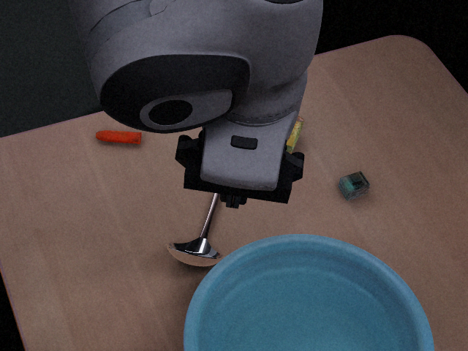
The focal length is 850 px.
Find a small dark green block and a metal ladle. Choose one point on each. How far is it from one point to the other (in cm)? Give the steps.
Small dark green block: pixel (356, 188), depth ≈ 110.0 cm
Metal ladle: pixel (198, 254), depth ≈ 104.0 cm
Offset in the image plane ≈ 21.6 cm
Depth offset = 110.0 - 104.0 = 6.0 cm
Distance = √(offset in the image plane² + depth offset²) = √(21.6² + 6.0²) = 22.4 cm
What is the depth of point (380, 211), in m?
1.10
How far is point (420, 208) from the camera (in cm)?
111.0
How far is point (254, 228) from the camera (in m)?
1.07
